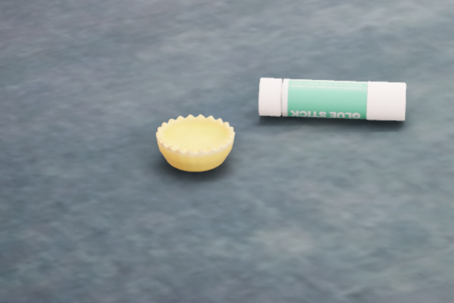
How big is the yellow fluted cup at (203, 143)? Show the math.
Real span ≈ 4.5 cm
Endpoints: (157, 143), (232, 143)
Span in pixels = 232 - 157 = 75 px
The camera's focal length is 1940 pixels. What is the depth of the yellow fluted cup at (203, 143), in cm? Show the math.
Distance = focal length · real span / span in pixels = 1940 · 4.5 / 75 = 116.4 cm
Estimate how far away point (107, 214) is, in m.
1.120
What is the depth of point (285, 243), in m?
1.095
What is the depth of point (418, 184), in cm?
115.7
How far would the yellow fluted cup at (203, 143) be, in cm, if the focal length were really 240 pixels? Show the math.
Distance = focal length · real span / span in pixels = 240 · 4.5 / 75 = 14.4 cm
